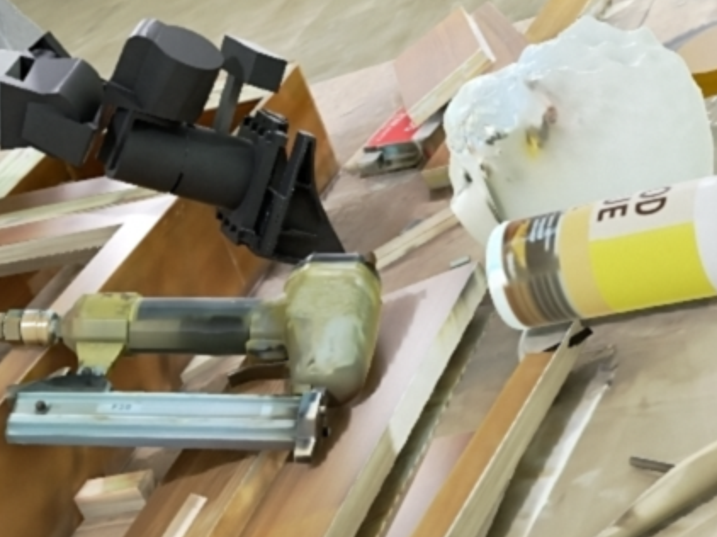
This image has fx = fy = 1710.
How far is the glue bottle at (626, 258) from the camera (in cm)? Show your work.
True size ~ 7.5 cm
Edges: (616, 197), (636, 309)
Size in pixels = sqrt((636 - 616)**2 + (309 - 197)**2) = 114 px
Distance = focal length * true size / size in pixels = 1710 * 7.5 / 114 = 112.5 cm
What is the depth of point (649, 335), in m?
1.12
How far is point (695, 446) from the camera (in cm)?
99.3
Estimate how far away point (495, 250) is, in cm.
116.1
